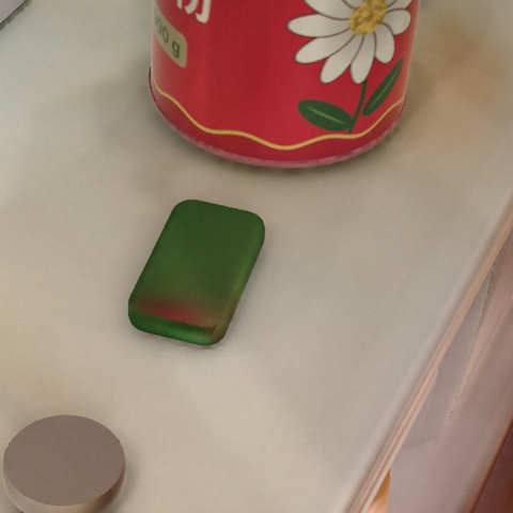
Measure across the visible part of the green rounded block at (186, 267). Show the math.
Real span ≈ 4.4 cm
Edge pixels: (151, 252), (243, 291)
Span in pixels = √((243 − 151)² + (291 − 252)²) = 100 px
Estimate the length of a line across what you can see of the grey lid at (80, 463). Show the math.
Real span ≈ 4.7 cm
Edge pixels: (2, 463), (125, 463)
Span in pixels = 125 − 2 = 123 px
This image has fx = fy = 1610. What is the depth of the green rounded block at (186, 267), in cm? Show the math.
Distance = focal length × real span / span in pixels = 1610 × 4.4 / 100 = 70.8 cm
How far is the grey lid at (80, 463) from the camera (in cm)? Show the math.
Distance = focal length × real span / span in pixels = 1610 × 4.7 / 123 = 61.5 cm
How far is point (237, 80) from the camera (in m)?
0.742
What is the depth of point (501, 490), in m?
1.203
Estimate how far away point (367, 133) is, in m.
0.775
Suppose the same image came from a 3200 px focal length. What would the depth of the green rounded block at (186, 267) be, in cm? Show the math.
Distance = focal length × real span / span in pixels = 3200 × 4.4 / 100 = 140.8 cm
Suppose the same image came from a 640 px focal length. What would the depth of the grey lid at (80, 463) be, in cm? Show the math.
Distance = focal length × real span / span in pixels = 640 × 4.7 / 123 = 24.5 cm
